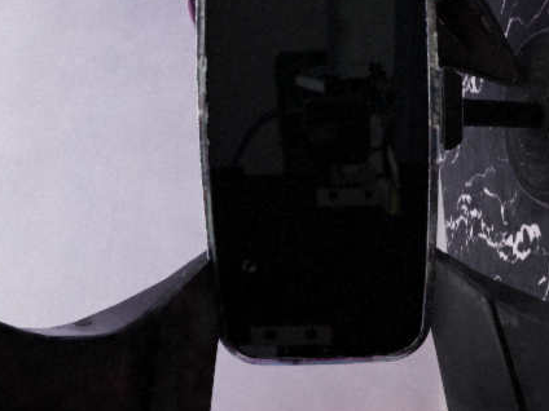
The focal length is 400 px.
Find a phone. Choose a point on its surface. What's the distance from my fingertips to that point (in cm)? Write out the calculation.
Where the fingertips would meet: at (322, 242), depth ≈ 14.3 cm
Phone: at (347, 291), depth ≈ 13.3 cm
Forward = object depth - fingertip depth = 13.3 - 14.3 = -1.0 cm
Right of the fingertips ≈ 0.8 cm
Down from the fingertips ≈ 1.6 cm
Distance = √(forward² + right² + down²) = √((-1.0)² + 0.8² + 1.6²) = 2.0 cm
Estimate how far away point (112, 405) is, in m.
0.06
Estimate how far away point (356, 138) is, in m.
0.12
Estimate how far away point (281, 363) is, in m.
0.14
